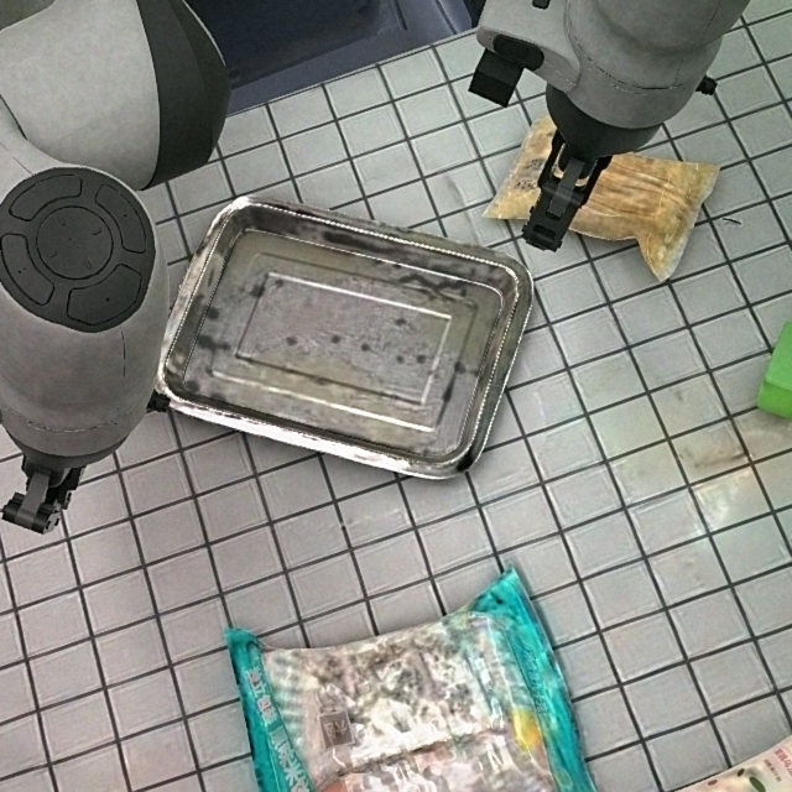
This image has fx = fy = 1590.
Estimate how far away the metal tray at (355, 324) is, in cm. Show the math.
Physical size: about 25.7 cm
Edge pixels: (177, 293), (508, 376)
Size in pixels = sqrt((508 - 177)^2 + (376 - 293)^2) = 341 px
Depth = focal length * physical size / size in pixels = 1590 * 25.7 / 341 = 119.8 cm
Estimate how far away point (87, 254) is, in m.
0.67
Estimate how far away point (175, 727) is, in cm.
108.0
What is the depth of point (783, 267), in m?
1.18
